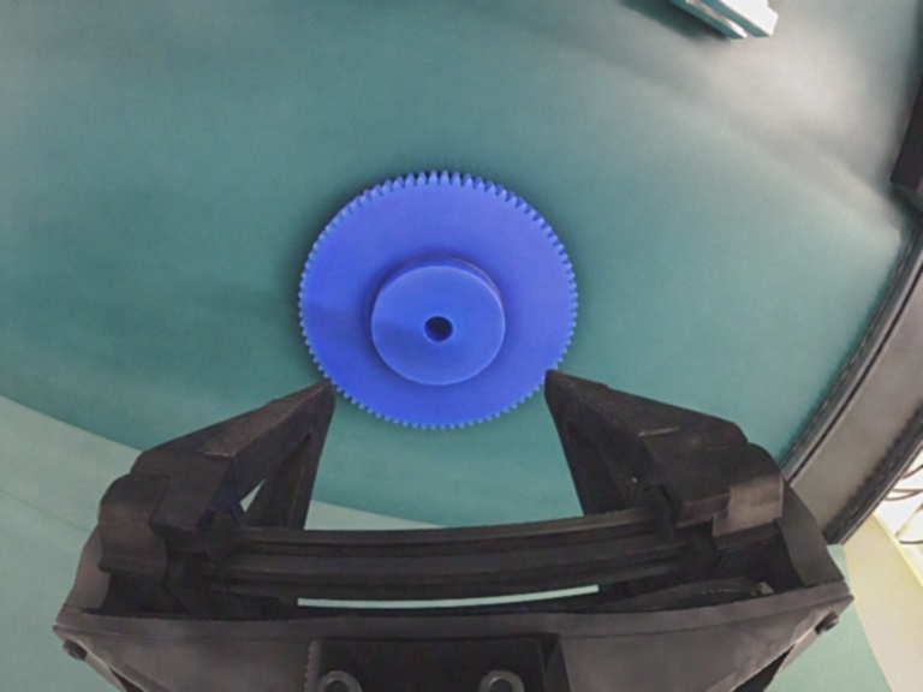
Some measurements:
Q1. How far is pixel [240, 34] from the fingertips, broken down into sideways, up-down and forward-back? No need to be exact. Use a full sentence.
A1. To land the fingertips on pixel [240, 34], translate the gripper 8cm to the left, 13cm up and 7cm forward.

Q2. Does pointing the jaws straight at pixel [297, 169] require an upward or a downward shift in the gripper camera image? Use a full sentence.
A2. To point straight at pixel [297, 169], the robot's hand shifts in its camera picture up.

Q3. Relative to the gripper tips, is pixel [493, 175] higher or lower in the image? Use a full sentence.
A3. Pixel [493, 175] is higher in the image.

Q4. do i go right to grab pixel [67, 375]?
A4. No

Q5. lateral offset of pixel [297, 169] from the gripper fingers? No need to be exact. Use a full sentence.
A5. The lateral shift required before the jaws line up with pixel [297, 169] is 6cm to the left.

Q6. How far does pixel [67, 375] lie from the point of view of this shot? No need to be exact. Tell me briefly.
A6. Pixel [67, 375] lies at roughly 23cm from the camera.

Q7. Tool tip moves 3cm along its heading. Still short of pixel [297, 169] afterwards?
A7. Yes

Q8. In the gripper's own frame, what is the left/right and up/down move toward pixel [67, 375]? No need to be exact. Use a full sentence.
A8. It's 24cm to the left and 4cm down in the gripper's frame.

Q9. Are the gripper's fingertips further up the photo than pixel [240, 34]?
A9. No.

